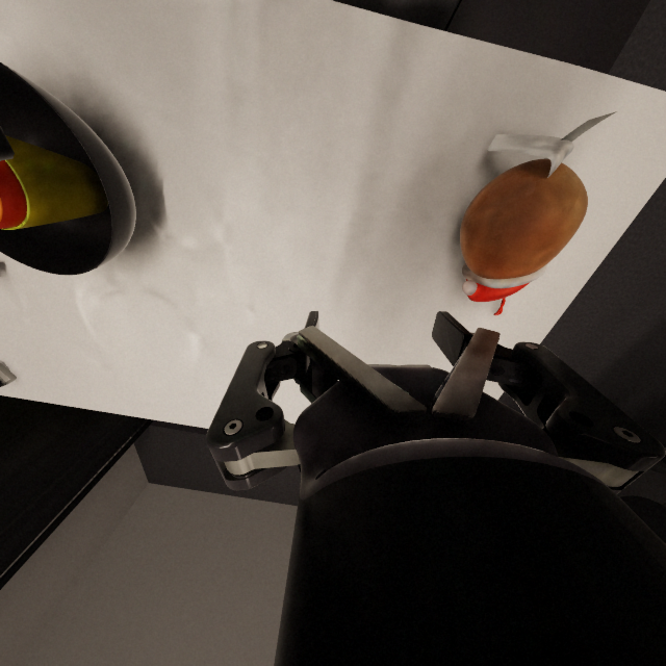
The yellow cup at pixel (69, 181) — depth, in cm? 21.3 centimetres
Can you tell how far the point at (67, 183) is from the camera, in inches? 8.3 inches
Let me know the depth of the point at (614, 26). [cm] 64.7 centimetres
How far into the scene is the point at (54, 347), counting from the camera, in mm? 378 millimetres
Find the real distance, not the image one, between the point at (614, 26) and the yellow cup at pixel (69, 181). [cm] 139.8 centimetres
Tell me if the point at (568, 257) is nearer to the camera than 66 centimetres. Yes
